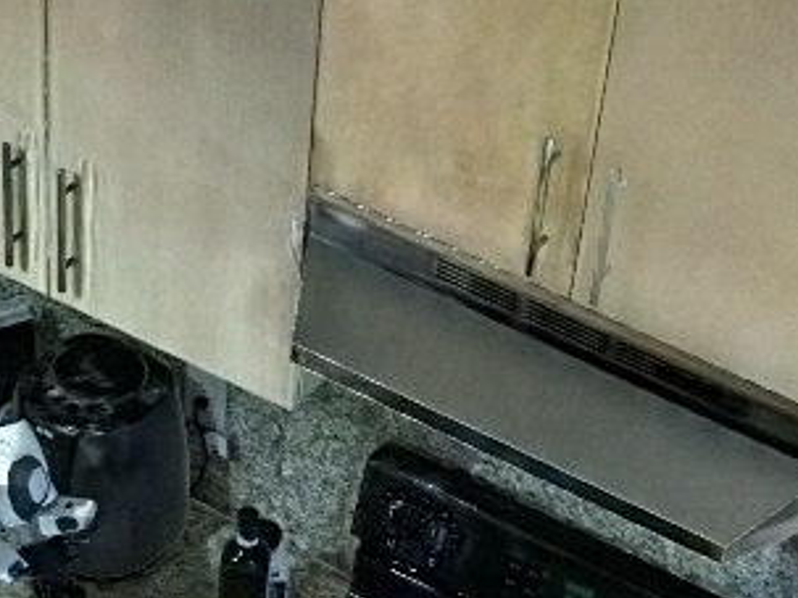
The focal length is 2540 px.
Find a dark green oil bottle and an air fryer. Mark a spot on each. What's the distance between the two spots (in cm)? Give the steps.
Dark green oil bottle: pixel (248, 565), depth ≈ 379.1 cm
Air fryer: pixel (133, 438), depth ≈ 386.0 cm
Difference in the image plane ≈ 26.8 cm
Depth difference = 386.0 - 379.1 = 6.9 cm
Total distance = √(difference in the image plane² + depth difference²) = √(26.8² + 6.9²) = 27.7 cm
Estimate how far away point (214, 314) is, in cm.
348.2
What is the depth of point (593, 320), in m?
3.18
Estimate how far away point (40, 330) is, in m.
4.13
